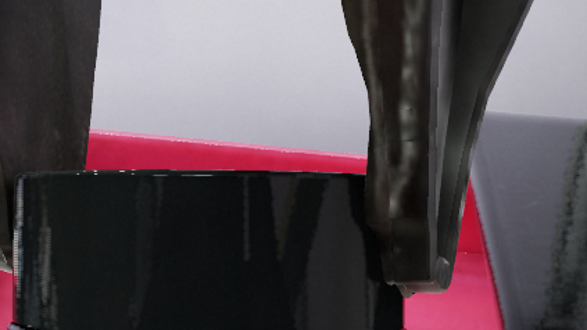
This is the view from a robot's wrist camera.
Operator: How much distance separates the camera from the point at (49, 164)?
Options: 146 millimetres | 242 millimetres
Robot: 146 millimetres
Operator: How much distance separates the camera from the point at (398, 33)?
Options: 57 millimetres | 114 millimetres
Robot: 114 millimetres
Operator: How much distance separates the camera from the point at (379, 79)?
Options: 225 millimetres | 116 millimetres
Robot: 116 millimetres
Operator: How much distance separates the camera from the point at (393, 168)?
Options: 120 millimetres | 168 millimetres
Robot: 120 millimetres
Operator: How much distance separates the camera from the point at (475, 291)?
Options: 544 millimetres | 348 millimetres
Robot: 348 millimetres
